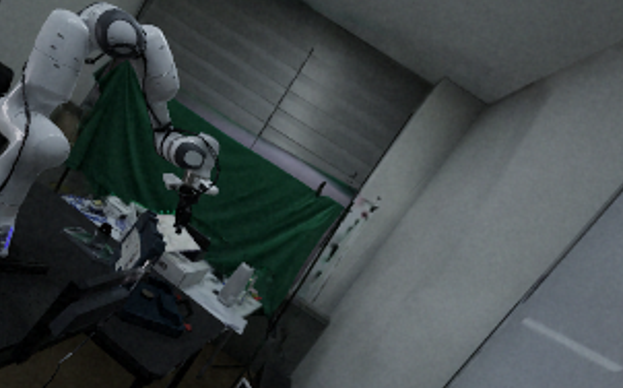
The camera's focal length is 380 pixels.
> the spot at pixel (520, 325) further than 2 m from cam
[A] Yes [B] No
[B] No
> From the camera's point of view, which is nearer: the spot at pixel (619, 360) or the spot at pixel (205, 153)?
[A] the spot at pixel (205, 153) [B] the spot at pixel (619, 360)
[B] the spot at pixel (619, 360)
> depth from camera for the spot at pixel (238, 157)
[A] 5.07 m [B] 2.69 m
[B] 2.69 m
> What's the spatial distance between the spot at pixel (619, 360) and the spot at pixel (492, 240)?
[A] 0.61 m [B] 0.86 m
[B] 0.86 m
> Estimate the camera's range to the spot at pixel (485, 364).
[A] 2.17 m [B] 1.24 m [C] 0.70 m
[B] 1.24 m
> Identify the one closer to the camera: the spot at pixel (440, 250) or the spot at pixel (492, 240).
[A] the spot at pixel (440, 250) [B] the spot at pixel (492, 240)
[B] the spot at pixel (492, 240)
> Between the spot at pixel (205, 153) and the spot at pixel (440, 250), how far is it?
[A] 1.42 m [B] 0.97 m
[A] 1.42 m
